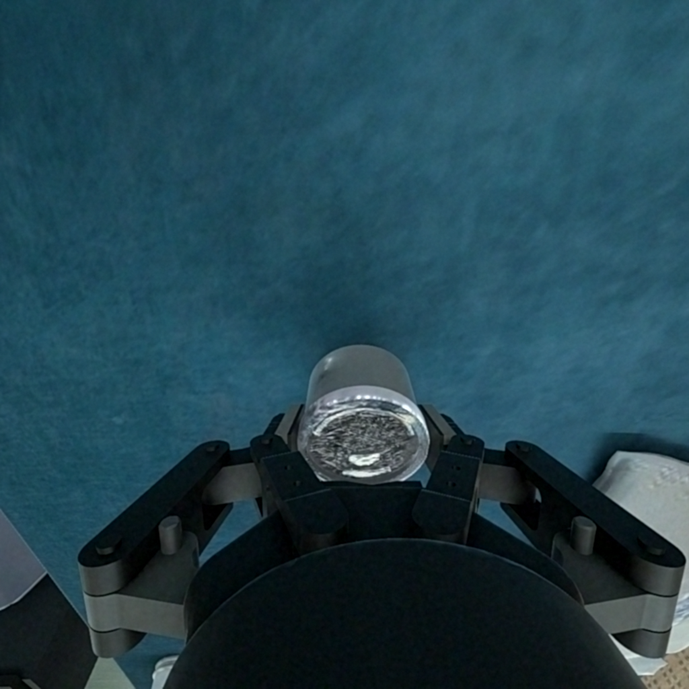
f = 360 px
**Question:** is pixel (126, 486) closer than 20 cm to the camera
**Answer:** no

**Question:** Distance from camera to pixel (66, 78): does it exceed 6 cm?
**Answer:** yes

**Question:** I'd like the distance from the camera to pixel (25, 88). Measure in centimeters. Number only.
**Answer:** 14.8

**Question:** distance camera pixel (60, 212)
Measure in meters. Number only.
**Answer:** 0.173

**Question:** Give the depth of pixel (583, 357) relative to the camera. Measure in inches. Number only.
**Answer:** 8.8

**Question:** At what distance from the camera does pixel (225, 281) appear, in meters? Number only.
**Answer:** 0.193

